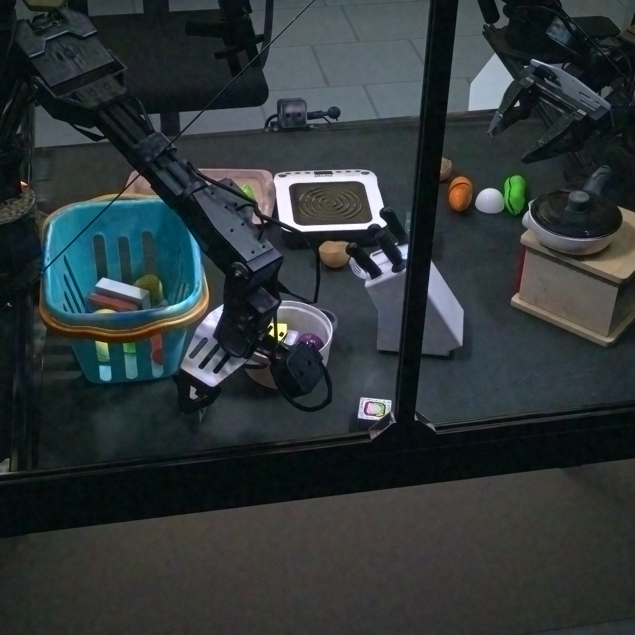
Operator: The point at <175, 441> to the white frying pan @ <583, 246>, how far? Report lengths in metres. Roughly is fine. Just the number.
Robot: 0.6
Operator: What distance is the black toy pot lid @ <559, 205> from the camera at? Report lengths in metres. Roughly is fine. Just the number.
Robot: 1.4
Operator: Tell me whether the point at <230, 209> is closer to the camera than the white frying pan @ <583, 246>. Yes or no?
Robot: yes
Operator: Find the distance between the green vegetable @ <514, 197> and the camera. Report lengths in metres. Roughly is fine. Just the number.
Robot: 1.7
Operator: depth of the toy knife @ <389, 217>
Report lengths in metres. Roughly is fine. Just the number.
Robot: 1.4
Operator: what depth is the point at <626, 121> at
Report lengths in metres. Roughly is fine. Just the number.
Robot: 1.7
